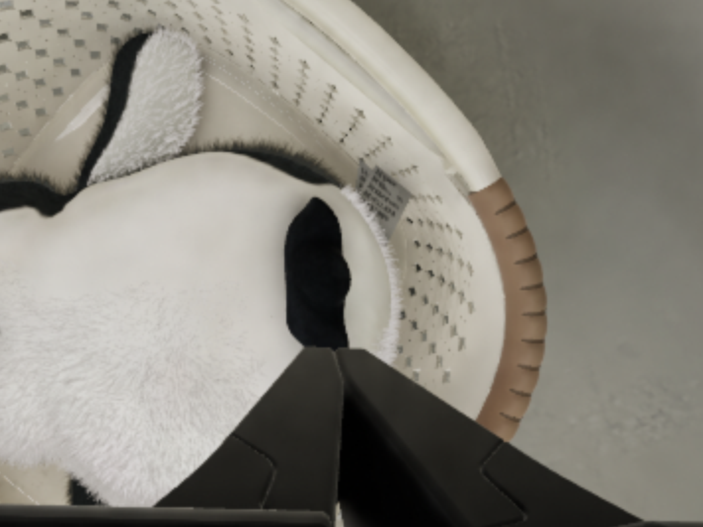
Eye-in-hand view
**Depth-wise, the spot at (476, 387) or the spot at (44, 247): which comes first?
(1) the spot at (44, 247) (2) the spot at (476, 387)**
(2) the spot at (476, 387)

**Which is farther from the spot the photo was taken from, the spot at (378, 196) or the spot at (482, 431)?
(1) the spot at (482, 431) (2) the spot at (378, 196)**
(2) the spot at (378, 196)

**is the spot at (638, 297) further away than 20 centimeters from cam
(1) Yes (2) No**
(1) Yes

